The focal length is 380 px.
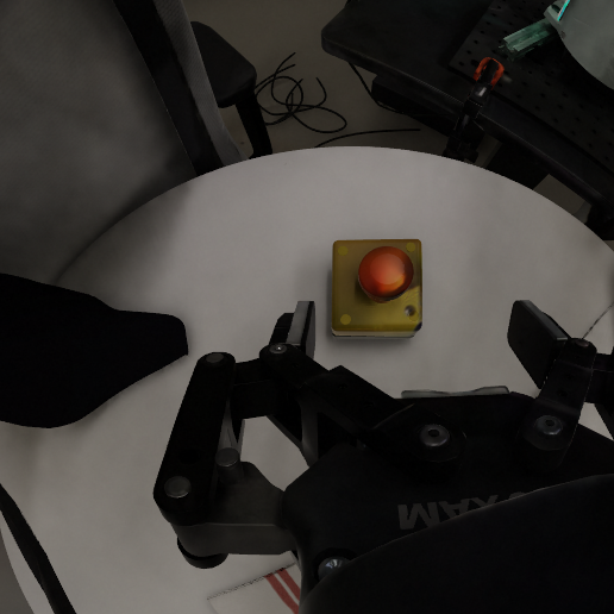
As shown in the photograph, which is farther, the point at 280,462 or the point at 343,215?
the point at 343,215

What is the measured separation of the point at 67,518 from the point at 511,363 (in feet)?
1.655

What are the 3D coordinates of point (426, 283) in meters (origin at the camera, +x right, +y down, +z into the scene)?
(0.110, -0.020, 0.338)

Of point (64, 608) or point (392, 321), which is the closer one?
point (64, 608)

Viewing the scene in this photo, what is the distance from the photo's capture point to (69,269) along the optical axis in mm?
371

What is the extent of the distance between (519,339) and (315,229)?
0.798ft

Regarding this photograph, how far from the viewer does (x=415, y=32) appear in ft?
1.197

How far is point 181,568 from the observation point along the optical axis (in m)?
0.319

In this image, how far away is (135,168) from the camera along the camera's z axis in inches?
12.98

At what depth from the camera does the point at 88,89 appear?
19.9 centimetres

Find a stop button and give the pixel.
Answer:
(367, 276)

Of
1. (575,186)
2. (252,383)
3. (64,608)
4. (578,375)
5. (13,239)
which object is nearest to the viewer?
(64,608)

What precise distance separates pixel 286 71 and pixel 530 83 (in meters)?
1.121

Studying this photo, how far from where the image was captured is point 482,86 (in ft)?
1.003

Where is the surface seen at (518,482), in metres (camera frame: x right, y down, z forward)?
(0.043, 0.037, 0.065)

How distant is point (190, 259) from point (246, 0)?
5.307ft

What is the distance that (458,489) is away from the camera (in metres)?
0.066

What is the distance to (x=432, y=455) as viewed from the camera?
6.6cm
